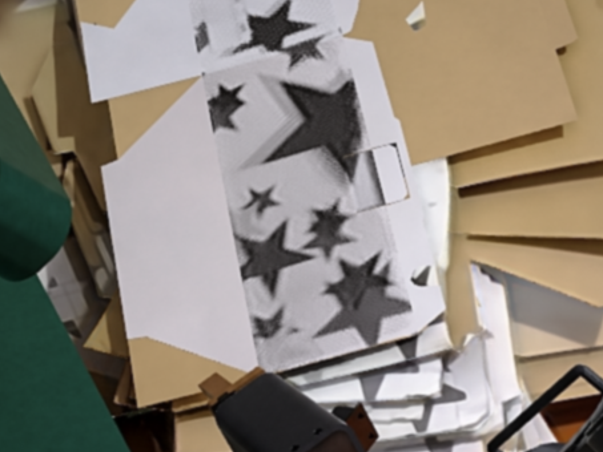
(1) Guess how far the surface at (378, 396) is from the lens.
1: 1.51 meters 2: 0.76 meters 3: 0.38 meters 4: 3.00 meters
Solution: 1
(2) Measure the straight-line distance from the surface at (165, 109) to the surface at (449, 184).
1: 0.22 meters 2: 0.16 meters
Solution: 1
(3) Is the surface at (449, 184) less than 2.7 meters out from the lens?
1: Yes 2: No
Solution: 1
